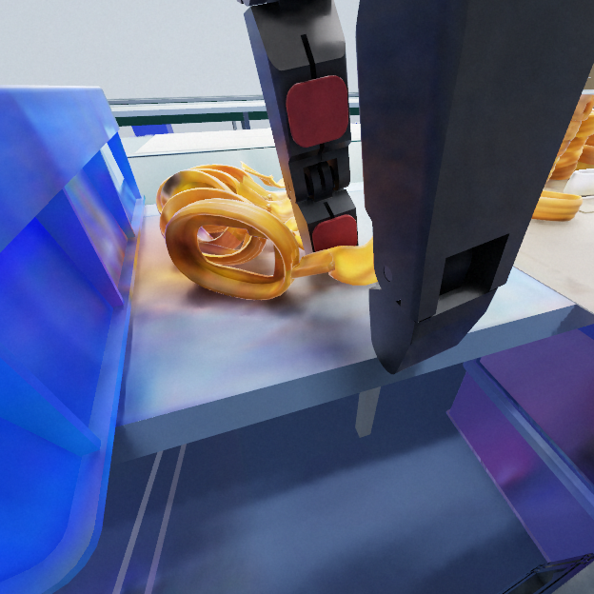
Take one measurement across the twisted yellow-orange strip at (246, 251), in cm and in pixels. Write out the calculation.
True size: about 15.1 cm
Opposite edges: (164, 231), (373, 283)
Size in the image = sqrt((373 - 164)^2 + (283 - 231)^2) = 215 px
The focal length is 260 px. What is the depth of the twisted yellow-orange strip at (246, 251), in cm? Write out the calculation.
Depth = focal length * true size / size in the image = 260 * 15.1 / 215 = 18.3 cm
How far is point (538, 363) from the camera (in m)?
0.571
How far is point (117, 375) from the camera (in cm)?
13.3
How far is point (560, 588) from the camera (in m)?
0.335
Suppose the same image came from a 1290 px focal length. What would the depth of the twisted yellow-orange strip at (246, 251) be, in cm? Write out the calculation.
Depth = focal length * true size / size in the image = 1290 * 15.1 / 215 = 90.6 cm
